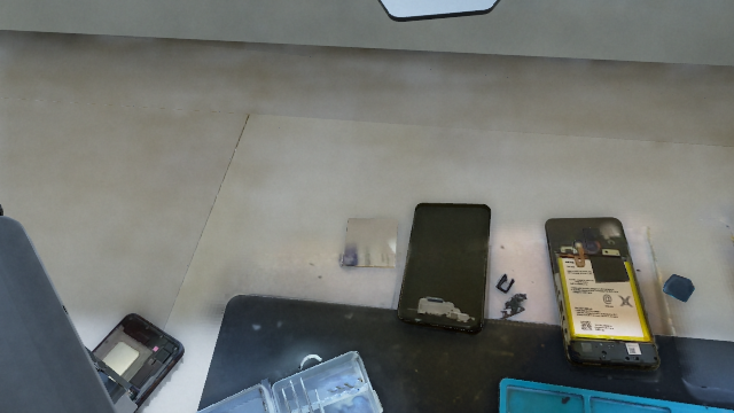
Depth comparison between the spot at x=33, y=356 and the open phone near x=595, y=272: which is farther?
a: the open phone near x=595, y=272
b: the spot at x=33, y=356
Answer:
a
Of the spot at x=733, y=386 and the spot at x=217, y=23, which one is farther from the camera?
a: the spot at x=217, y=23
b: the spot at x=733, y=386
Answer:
a
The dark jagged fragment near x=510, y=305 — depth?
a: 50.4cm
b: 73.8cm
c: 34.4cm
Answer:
a
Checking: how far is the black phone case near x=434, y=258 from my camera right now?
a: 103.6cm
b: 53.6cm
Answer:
b
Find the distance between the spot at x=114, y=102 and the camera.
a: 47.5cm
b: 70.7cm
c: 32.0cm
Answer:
b
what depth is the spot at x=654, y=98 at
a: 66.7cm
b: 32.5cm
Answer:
a
